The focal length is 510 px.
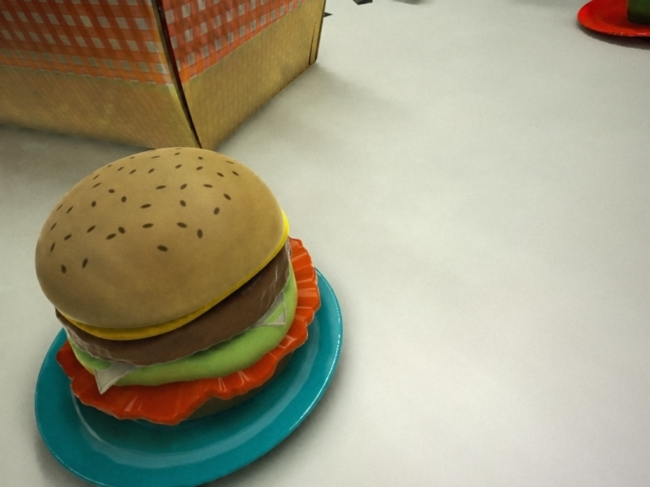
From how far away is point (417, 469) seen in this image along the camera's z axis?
139mm

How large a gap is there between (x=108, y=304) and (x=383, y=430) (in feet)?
0.274

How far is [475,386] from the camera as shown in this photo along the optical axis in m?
0.157

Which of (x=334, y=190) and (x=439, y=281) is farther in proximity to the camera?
(x=334, y=190)

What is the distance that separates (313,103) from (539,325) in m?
0.203

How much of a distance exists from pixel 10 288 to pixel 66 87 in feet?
0.388

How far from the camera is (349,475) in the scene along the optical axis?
0.459ft

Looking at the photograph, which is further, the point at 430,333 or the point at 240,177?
the point at 430,333

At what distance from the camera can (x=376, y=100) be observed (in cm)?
31.3

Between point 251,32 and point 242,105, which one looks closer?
point 251,32

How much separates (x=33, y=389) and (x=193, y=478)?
7.7cm

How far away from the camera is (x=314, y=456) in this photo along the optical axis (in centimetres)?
14.5

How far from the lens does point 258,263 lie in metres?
0.131

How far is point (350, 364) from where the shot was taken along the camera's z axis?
16.7 cm

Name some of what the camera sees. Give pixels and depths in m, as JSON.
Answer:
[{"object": "toy hamburger", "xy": [209, 205], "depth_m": 0.126}, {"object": "toy food", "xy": [165, 325], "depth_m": 0.122}]

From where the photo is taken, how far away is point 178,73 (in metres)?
0.240

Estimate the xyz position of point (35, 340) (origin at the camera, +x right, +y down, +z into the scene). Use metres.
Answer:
(-0.107, 0.036, 0.191)

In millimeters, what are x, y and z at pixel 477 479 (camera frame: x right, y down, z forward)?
(40, 62, 136)
